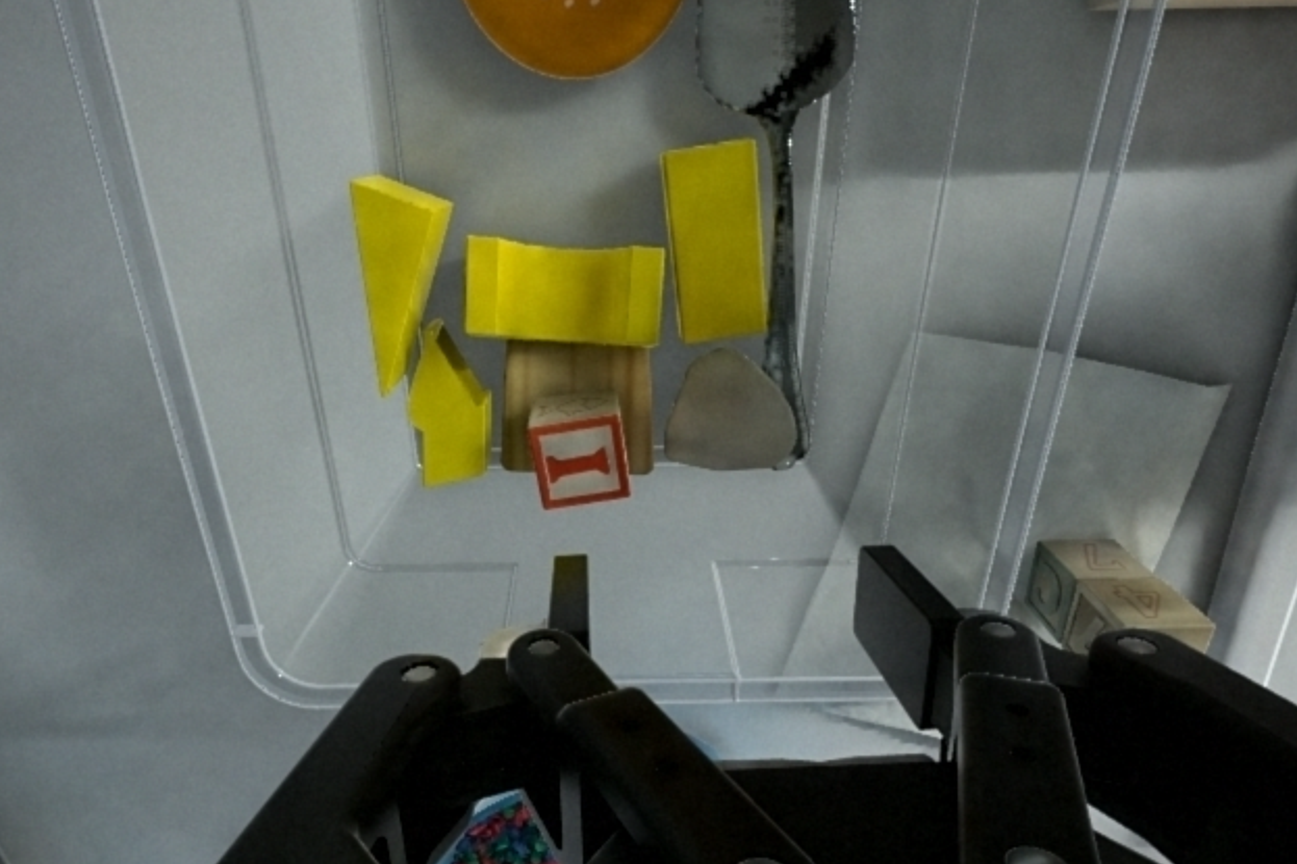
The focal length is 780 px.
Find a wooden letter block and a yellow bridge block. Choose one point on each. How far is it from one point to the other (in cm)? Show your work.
Wooden letter block: at (569, 432), depth ~ 25.4 cm
Yellow bridge block: at (588, 286), depth ~ 25.6 cm
Offset across the image ~ 4.8 cm
Depth offset = 25.6 - 25.4 = 0.2 cm
Distance = sqrt(offset across the image**2 + depth offset**2) = sqrt(4.8**2 + 0.2**2) = 4.8 cm
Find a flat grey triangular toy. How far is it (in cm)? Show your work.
Pixel: (710, 432)
Opposite edges: (730, 348), (730, 469)
Apparent span = 469 - 348 = 121 px
Actual span ~ 4.6 cm
Distance = focal length * actual span / apparent span = 780 * 4.6 / 121 = 29.7 cm
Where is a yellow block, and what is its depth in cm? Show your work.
Pixel: (721, 221)
Opposite edges: (707, 145), (726, 336)
Apparent span = sqrt((726 - 707)**2 + (336 - 145)**2) = 192 px
Actual span ~ 5.9 cm
Distance = focal length * actual span / apparent span = 780 * 5.9 / 192 = 24.0 cm
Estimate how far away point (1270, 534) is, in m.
0.305
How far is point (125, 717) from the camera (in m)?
0.358
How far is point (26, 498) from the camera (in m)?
0.309
